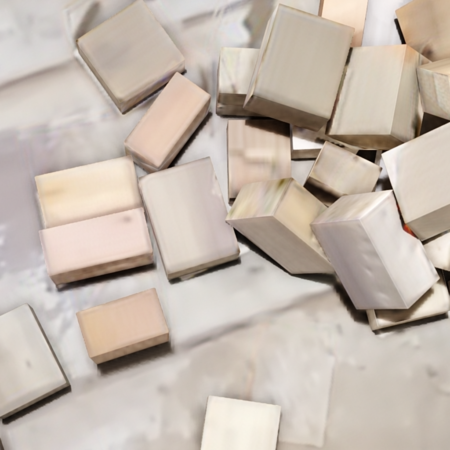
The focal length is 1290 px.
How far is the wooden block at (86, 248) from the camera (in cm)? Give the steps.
True span ≈ 3.4 cm
Opposite edges: (44, 258), (148, 235)
Span in pixels = √((148 - 44)² + (258 - 235)²) = 107 px
Distance = focal length · true span / span in pixels = 1290 · 3.4 / 107 = 41.0 cm
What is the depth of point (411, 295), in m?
0.398
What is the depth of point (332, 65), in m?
0.404
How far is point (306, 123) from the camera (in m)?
0.412
